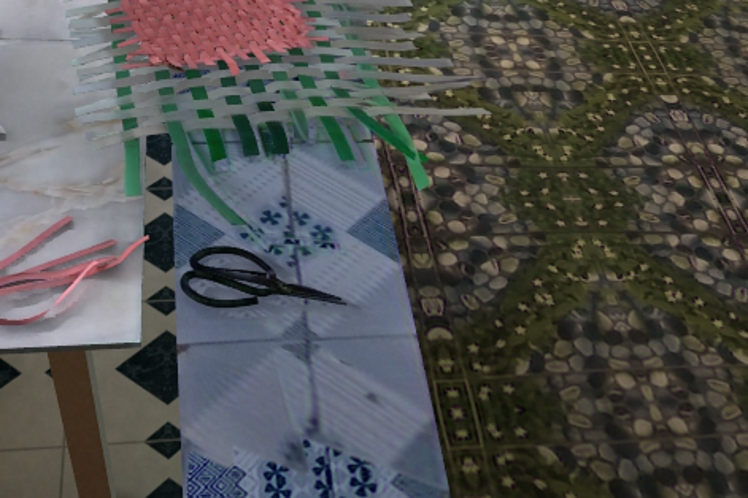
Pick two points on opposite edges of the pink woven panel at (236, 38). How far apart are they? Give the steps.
Real size ≈ 24.8 cm
Edge pixels: (131, 38), (328, 38)
Apparent size = 328 - 131 = 197 px
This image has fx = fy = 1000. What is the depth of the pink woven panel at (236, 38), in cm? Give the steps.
Depth = focal length × real size / apparent size = 1000 × 24.8 / 197 = 125.9 cm
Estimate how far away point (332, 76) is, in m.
1.266
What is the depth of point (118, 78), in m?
1.229
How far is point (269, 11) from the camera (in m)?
1.335
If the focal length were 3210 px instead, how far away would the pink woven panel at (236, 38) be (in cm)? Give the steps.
Depth = focal length × real size / apparent size = 3210 × 24.8 / 197 = 404.1 cm
